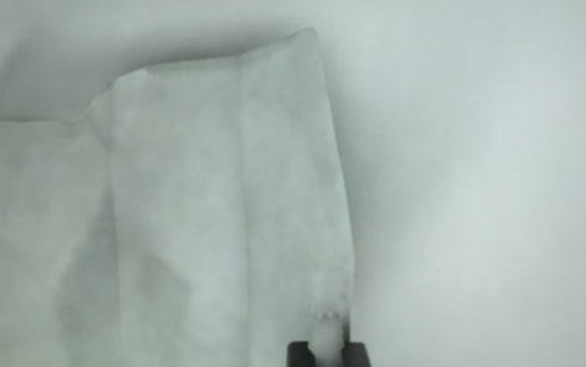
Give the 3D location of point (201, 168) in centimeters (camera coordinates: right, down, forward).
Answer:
(-3.0, -0.5, 19.9)

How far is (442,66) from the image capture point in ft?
0.67

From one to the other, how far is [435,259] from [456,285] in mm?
12

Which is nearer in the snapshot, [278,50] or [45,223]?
[278,50]

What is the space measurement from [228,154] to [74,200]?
0.06 meters

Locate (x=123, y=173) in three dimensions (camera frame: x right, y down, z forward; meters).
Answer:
(-0.057, -0.003, 0.205)

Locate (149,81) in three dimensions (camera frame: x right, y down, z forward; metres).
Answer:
(-0.047, -0.034, 0.200)

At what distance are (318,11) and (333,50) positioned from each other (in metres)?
0.01

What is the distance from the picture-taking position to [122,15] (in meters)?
0.20

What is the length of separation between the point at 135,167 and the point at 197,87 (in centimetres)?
3.5

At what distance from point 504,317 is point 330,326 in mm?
86

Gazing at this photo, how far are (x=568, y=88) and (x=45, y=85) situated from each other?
177 millimetres

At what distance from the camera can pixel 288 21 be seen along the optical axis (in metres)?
0.20

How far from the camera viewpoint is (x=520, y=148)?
0.679 ft

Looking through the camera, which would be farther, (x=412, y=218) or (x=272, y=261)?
(x=412, y=218)

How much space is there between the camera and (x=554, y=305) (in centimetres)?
21.2

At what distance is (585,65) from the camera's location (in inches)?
8.04

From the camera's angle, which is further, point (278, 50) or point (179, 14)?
point (179, 14)

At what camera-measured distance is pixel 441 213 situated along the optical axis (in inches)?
8.25

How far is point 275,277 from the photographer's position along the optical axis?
18.3cm

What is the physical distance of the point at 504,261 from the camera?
0.21m
